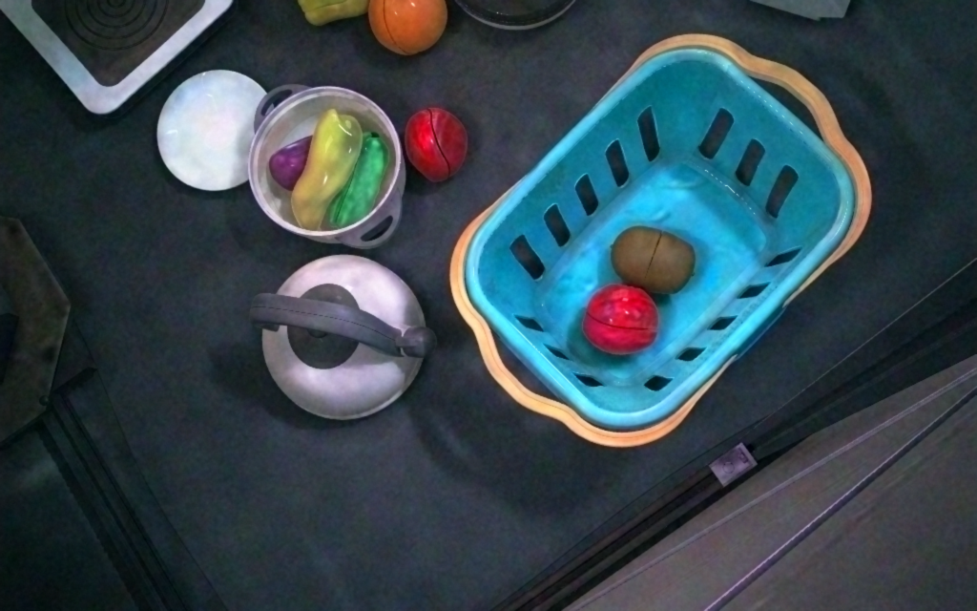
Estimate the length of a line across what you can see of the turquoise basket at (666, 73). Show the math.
Real size: about 29.0 cm
Edges: (506, 391), (813, 85)
Size in pixels = sqrt((813 - 506)^2 + (391 - 85)^2) = 433 px
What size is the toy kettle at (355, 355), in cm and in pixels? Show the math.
Real size: about 12.3 cm
Edges: (300, 267), (387, 406)
Size in pixels = sqrt((387 - 300)^2 + (406 - 267)^2) = 164 px
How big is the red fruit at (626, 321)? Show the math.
Real size: about 5.3 cm
Edges: (586, 311), (657, 329)
Size in pixels = sqrt((657 - 586)^2 + (329 - 311)^2) = 73 px
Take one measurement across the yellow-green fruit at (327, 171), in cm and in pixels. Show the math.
Real size: about 3.4 cm
Edges: (306, 164), (348, 179)
Size in pixels = sqrt((348 - 306)^2 + (179 - 164)^2) = 45 px
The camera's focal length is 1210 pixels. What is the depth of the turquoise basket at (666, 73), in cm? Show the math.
Distance from the camera = focal length * real size / size in pixels = 1210 * 29.0 / 433 = 81.0 cm
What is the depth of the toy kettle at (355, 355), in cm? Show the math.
Distance from the camera = focal length * real size / size in pixels = 1210 * 12.3 / 164 = 90.8 cm
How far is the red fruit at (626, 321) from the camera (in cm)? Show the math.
Distance from the camera = focal length * real size / size in pixels = 1210 * 5.3 / 73 = 87.8 cm
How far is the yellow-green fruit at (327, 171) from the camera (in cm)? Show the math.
Distance from the camera = focal length * real size / size in pixels = 1210 * 3.4 / 45 = 91.4 cm
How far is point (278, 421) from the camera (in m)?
0.94
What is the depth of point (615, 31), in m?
0.96
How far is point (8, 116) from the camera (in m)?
1.01
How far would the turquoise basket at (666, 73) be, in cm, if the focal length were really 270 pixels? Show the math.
Distance from the camera = focal length * real size / size in pixels = 270 * 29.0 / 433 = 18.1 cm
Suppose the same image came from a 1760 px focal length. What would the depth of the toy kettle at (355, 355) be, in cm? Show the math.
Distance from the camera = focal length * real size / size in pixels = 1760 * 12.3 / 164 = 132.0 cm
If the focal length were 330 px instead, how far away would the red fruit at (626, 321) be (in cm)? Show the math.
Distance from the camera = focal length * real size / size in pixels = 330 * 5.3 / 73 = 24.0 cm
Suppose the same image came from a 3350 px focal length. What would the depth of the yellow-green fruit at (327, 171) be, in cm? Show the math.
Distance from the camera = focal length * real size / size in pixels = 3350 * 3.4 / 45 = 253.1 cm
